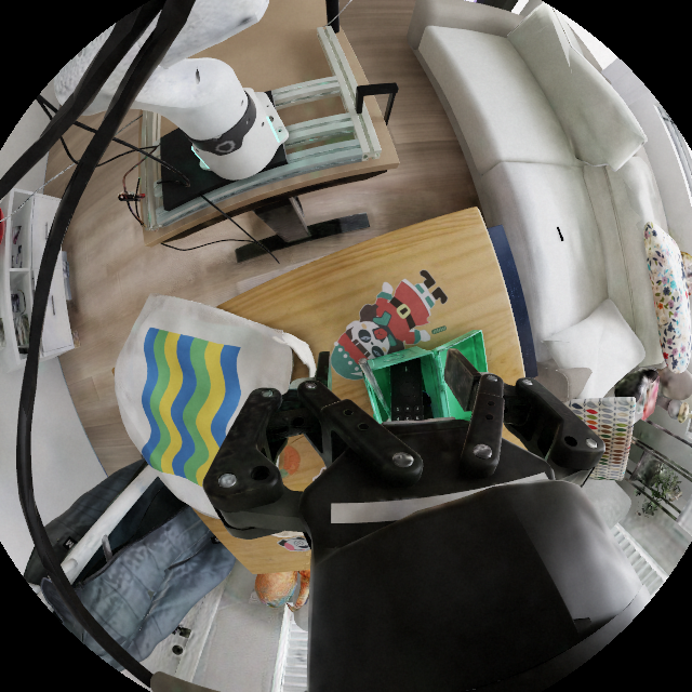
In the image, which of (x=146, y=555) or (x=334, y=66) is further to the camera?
(x=334, y=66)

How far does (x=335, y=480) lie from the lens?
0.071 metres

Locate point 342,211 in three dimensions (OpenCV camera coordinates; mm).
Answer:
(-18, -629, 1174)

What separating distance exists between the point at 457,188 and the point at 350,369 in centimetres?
128.6

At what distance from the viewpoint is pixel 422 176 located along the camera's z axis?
3.731ft

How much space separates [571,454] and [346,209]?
1.299 metres

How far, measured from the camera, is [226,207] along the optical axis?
0.486 m

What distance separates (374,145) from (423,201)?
86.0 cm

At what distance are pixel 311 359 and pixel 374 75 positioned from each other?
1708 millimetres

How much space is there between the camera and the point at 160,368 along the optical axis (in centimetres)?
32.3

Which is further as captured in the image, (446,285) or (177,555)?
(177,555)

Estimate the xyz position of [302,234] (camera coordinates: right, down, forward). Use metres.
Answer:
(-0.181, -0.464, 1.060)

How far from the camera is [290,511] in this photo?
66 millimetres

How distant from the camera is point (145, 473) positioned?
1.648ft

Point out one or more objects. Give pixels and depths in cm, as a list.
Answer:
- white pillow (612, 334): 78.9 cm

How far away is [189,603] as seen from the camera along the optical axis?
346 millimetres

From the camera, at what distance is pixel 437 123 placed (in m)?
1.070
